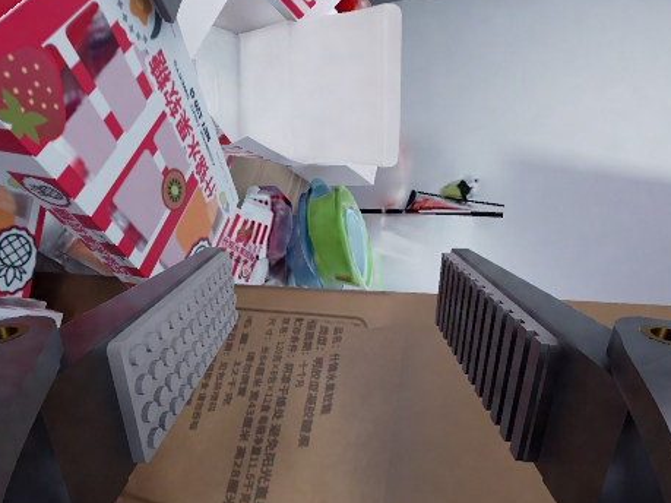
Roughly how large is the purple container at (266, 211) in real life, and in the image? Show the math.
True size ≈ 17.5 cm
Opposite edges: (266, 185), (266, 258)
Apparent size = 258 - 185 = 73 px
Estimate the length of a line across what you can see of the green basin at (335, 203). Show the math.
True size ≈ 23.7 cm
Opposite edges: (326, 194), (356, 286)
Apparent size = √((356 - 326)² + (286 - 194)²) = 97 px
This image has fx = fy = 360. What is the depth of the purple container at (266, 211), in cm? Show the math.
Depth = focal length · true size / apparent size = 360 · 17.5 / 73 = 86.3 cm
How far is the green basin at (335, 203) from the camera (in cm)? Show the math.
Depth = focal length · true size / apparent size = 360 · 23.7 / 97 = 88.0 cm
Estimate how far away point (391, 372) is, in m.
0.292
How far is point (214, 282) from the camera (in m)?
0.085
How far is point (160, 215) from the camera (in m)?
0.229
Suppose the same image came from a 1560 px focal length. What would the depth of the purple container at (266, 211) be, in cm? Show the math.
Depth = focal length · true size / apparent size = 1560 · 17.5 / 73 = 374.0 cm
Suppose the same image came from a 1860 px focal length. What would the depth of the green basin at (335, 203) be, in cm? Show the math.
Depth = focal length · true size / apparent size = 1860 · 23.7 / 97 = 454.5 cm
